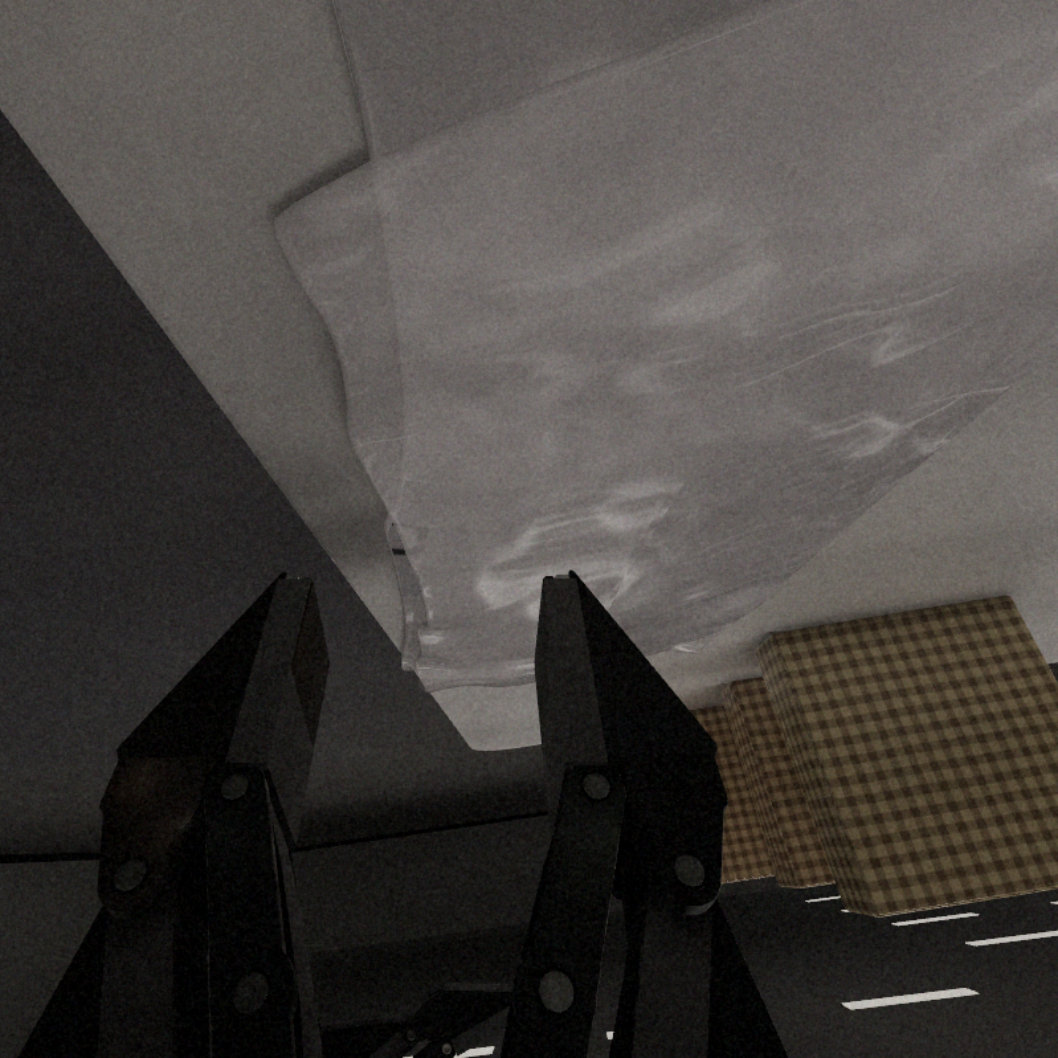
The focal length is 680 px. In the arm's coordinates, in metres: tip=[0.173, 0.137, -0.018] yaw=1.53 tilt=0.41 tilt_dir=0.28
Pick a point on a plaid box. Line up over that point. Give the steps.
Plaid box: pixel (1016, 791)
Where the gripper would land: (423, 567)
Error right in the image ~ 0.206 m
Error up in the image ~ -0.141 m
Image right, in the arm's axes = (cos(yaw), sin(yaw)) = (cos(1.53), sin(1.53)) = (0.041, 0.999)
Image up, in the arm's axes = (-sin(yaw), cos(yaw)) = (-0.999, 0.041)
Move = error right * image right + error up * image up = 0.206 * (0.041, 0.999) + (-0.141) * (-0.999, 0.041) = (0.149, 0.200) m
New position = tip + move = (0.173, 0.137) + (0.149, 0.200) = (0.322, 0.337) m
Distance to move = sqrt(0.149**2 + 0.200**2) = 0.249 m
Already lined up (within 0.02 m)? 0.249 >= 0.02, so no
